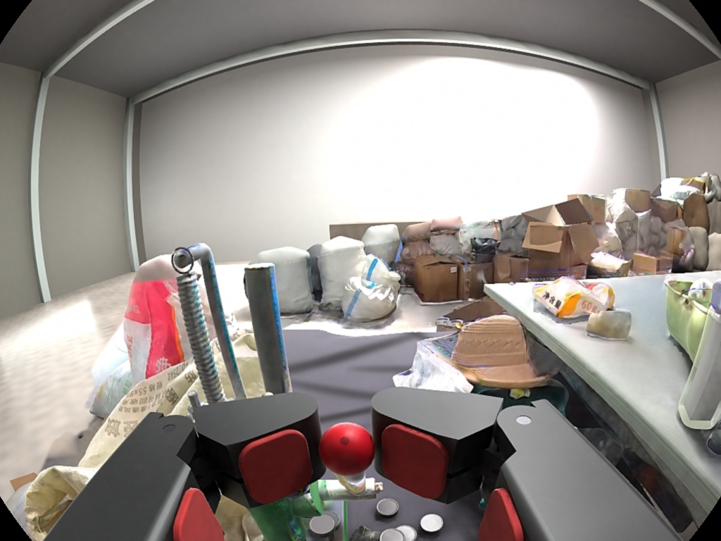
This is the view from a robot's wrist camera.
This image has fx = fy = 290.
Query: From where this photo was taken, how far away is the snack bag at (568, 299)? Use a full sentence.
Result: The distance from the camera to the snack bag at (568, 299) comes out to 20.5 inches.
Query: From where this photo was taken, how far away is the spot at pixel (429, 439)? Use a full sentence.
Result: The distance from the camera to the spot at pixel (429, 439) comes out to 3.6 inches.
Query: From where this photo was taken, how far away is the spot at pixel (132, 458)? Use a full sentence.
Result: The distance from the camera to the spot at pixel (132, 458) comes out to 2.5 inches.
